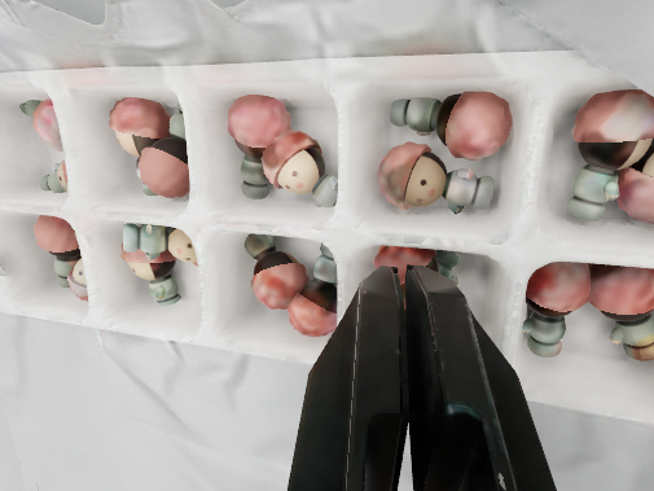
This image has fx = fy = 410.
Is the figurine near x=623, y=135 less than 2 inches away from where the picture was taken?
No.
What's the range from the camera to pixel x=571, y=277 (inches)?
4.0
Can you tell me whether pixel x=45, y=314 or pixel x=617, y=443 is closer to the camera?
pixel x=617, y=443
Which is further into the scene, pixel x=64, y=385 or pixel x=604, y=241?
pixel x=64, y=385
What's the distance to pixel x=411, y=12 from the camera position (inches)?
3.6
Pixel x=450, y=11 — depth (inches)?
3.5
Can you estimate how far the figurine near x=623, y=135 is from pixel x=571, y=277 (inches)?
1.4
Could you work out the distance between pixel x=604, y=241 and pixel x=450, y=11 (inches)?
2.5
